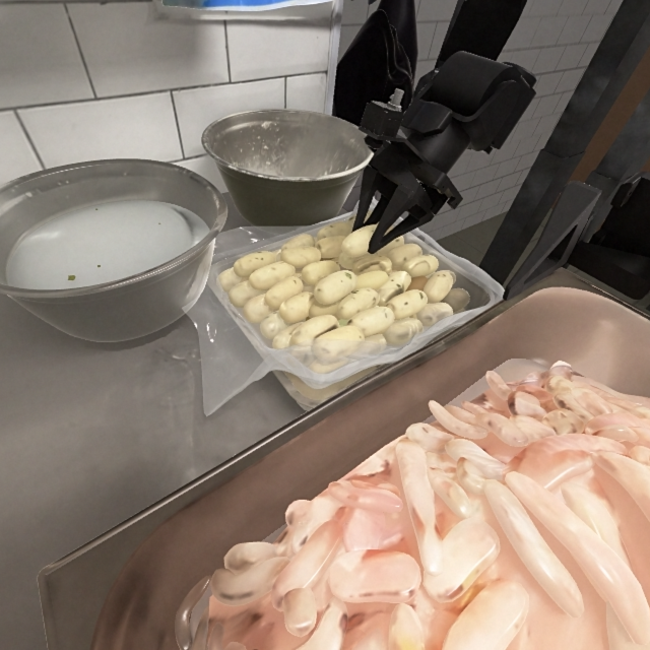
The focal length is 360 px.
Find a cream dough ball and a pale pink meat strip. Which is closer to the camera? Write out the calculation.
Cream dough ball: at (343, 278), depth ≈ 40.3 cm
Pale pink meat strip: at (410, 471), depth ≈ 26.3 cm
Compare the depths: 26.3 < 40.3
Closer to the camera: pale pink meat strip
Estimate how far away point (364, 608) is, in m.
0.211
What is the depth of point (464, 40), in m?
0.554
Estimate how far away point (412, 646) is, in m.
0.185
